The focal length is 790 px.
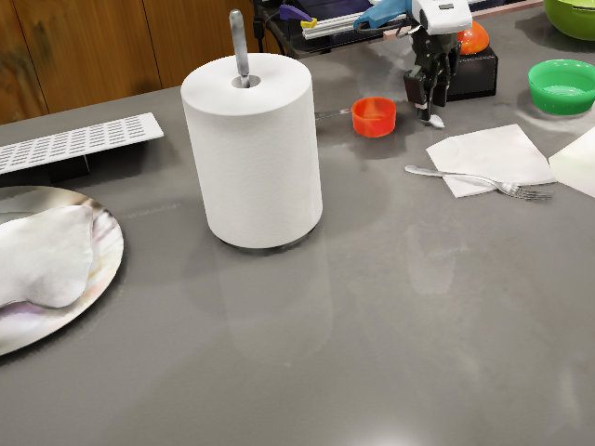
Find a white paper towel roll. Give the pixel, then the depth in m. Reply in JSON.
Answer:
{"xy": [252, 177], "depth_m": 0.999}

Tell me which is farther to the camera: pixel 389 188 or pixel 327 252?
pixel 389 188

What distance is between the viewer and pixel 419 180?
1183 millimetres

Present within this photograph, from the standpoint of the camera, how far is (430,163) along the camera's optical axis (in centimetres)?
121.7

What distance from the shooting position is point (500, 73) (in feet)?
4.642

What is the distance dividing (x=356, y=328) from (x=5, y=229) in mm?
520

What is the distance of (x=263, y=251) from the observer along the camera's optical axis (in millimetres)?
1082

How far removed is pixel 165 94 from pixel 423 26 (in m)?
0.537

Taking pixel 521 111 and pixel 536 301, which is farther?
pixel 521 111

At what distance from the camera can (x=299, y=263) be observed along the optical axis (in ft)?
3.483

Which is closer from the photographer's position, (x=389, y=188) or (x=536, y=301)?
(x=536, y=301)

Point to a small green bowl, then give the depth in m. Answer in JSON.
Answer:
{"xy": [566, 86], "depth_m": 1.349}

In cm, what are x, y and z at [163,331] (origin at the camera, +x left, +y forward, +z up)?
(16.6, 98.6, -13.4)

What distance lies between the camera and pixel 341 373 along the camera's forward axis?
2.972 ft

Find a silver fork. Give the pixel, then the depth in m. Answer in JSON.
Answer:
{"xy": [505, 186], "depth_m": 1.147}

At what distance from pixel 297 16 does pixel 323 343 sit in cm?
99.4

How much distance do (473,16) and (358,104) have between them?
551 millimetres

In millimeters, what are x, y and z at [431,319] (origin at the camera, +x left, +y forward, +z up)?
(-163, 959, -117)

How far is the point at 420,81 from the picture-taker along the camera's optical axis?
3.945 feet

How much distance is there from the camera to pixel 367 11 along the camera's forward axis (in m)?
1.196

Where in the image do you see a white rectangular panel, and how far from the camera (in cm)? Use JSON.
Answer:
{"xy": [57, 161], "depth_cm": 124.6}

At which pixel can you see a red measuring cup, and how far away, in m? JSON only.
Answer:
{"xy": [376, 119], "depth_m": 1.265}
